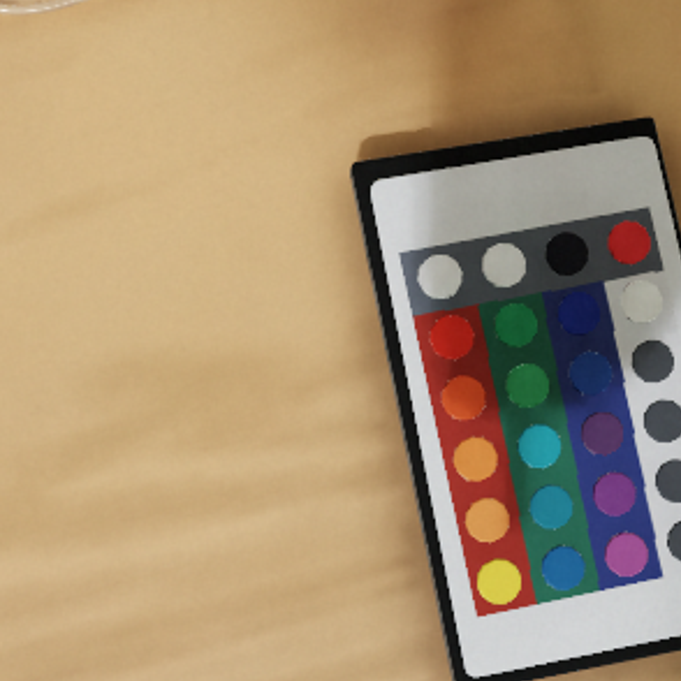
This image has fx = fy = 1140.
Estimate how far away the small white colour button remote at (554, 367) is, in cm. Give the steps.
Physical size ~ 9.2 cm
Endpoints: (508, 139), (615, 664)
Apparent size = sqrt((615 - 508)**2 + (664 - 139)**2) = 536 px
Depth = focal length * physical size / apparent size = 1140 * 9.2 / 536 = 19.6 cm
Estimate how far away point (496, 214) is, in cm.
19.5
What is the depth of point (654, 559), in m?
0.195
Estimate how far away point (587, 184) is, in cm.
19.7
